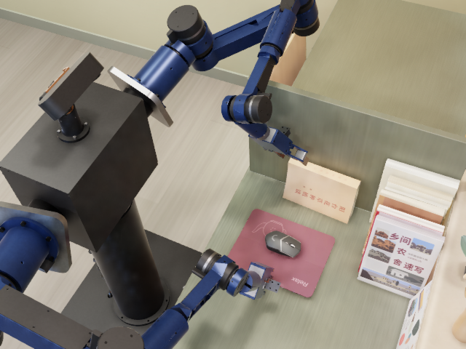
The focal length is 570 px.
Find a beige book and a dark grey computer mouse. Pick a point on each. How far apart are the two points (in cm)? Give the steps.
Beige book: pixel (306, 185), depth ≈ 166.0 cm
Dark grey computer mouse: pixel (279, 238), depth ≈ 160.1 cm
Difference across the image ≈ 17.0 cm
Depth difference = 166.0 - 160.1 = 5.9 cm
Distance = sqrt(difference across the image^2 + depth difference^2) = sqrt(17.0^2 + 5.9^2) = 18.0 cm
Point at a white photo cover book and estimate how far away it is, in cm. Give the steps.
Pixel: (398, 258)
Edges: (367, 247), (431, 269)
Apparent span = sqrt((431 - 367)^2 + (269 - 247)^2) = 68 px
True span ≈ 16.4 cm
Depth = focal length * true span / apparent span = 570 * 16.4 / 68 = 137.5 cm
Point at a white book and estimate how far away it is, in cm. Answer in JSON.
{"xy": [421, 177], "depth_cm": 143.6}
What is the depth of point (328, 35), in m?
2.16
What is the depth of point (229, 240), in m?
1.65
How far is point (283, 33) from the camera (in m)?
1.35
